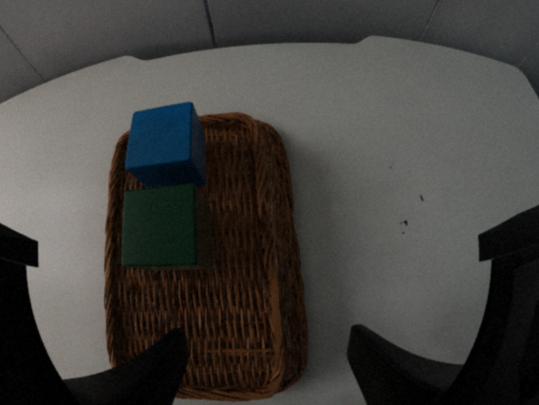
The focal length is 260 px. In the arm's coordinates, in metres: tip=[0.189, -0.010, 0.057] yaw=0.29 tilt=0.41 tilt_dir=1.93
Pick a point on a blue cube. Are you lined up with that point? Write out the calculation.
Blue cube: pixel (170, 128)
Where the gripper would land: (267, 323)
Offset right in the picture ~ -0.066 m
Offset up in the picture ~ 0.130 m
Picture right, in the arm's axes = (cos(yaw), sin(yaw)) = (cos(0.29), sin(0.29)) = (0.958, 0.286)
Picture up, in the arm's axes = (-sin(yaw), cos(yaw)) = (-0.286, 0.958)
Move = offset right * picture right + offset up * picture up = -0.066 * (0.958, 0.286) + 0.130 * (-0.286, 0.958) = (-0.100, 0.106) m
Target = tip + move = (0.189, -0.010) + (-0.100, 0.106) = (0.089, 0.096) m
Distance to move = sqrt((-0.100)**2 + 0.106**2) = 0.146 m
Lined up (within 0.02 m)? 0.146 >= 0.02, so no
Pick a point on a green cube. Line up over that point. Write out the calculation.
Green cube: pixel (150, 235)
Where the gripper would land: (267, 323)
Offset right in the picture ~ -0.070 m
Offset up in the picture ~ 0.057 m
Picture right, in the arm's axes = (cos(yaw), sin(yaw)) = (cos(0.29), sin(0.29)) = (0.958, 0.286)
Picture up, in the arm's axes = (-sin(yaw), cos(yaw)) = (-0.286, 0.958)
Move = offset right * picture right + offset up * picture up = -0.070 * (0.958, 0.286) + 0.057 * (-0.286, 0.958) = (-0.083, 0.035) m
Target = tip + move = (0.189, -0.010) + (-0.083, 0.035) = (0.106, 0.025) m
Distance to move = sqrt((-0.083)**2 + 0.035**2) = 0.090 m
Lined up before moving (within 0.02 m)? 0.090 >= 0.02, so no
